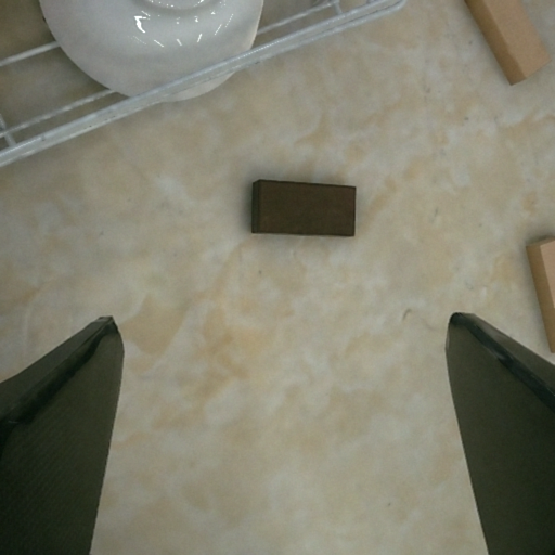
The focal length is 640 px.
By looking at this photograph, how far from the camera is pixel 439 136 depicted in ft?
1.344

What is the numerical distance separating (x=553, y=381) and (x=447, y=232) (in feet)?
1.050

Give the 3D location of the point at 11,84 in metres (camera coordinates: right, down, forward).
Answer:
(-0.139, -0.101, 0.333)

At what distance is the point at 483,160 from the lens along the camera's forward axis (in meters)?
0.420

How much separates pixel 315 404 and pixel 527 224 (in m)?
0.189

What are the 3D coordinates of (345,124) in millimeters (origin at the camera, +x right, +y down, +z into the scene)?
(41, -94, 390)

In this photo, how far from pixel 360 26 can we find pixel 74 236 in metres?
0.213

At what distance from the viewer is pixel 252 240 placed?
37.3 cm

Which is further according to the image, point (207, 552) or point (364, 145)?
point (364, 145)

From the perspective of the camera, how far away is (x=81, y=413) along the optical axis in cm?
12.1

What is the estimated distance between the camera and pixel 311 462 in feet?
1.264

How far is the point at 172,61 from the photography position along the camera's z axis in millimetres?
293

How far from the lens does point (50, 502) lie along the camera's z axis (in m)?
0.106

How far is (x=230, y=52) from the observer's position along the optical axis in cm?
30.7

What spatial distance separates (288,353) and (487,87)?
0.219 metres

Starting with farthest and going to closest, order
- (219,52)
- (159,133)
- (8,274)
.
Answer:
(159,133), (8,274), (219,52)

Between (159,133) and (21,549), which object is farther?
(159,133)
